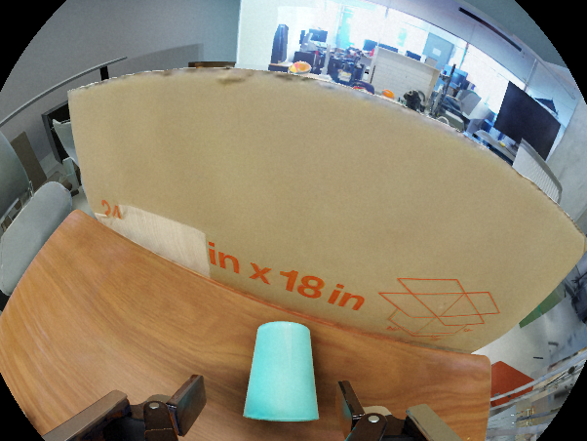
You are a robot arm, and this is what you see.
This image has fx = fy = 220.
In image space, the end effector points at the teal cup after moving up.
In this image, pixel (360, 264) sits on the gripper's right.
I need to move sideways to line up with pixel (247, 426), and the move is 19 mm left.
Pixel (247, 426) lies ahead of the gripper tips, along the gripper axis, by 10 mm.
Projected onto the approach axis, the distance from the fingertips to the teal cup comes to 8 mm.
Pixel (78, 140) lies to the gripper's left.
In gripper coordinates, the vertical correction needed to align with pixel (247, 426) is 46 mm down.
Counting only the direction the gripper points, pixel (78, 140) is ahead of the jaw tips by 24 mm.
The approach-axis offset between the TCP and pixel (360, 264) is 46 mm.
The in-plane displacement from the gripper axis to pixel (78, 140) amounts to 252 mm left and 216 mm up.
